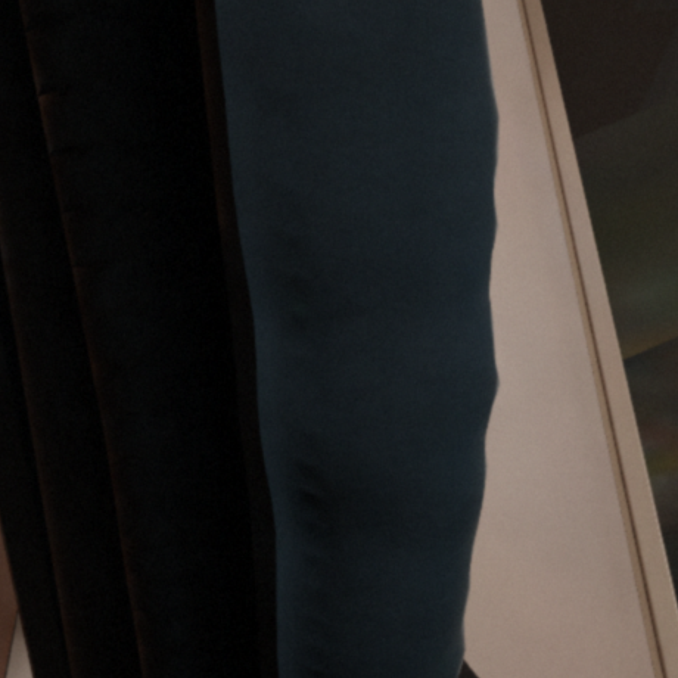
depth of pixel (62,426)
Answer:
~3.1 inches
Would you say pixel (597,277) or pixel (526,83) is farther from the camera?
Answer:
pixel (526,83)
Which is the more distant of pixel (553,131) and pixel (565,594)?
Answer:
pixel (553,131)
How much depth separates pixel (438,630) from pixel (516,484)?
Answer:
~15.4 inches
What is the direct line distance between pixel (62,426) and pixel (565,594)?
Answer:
~15.4 inches
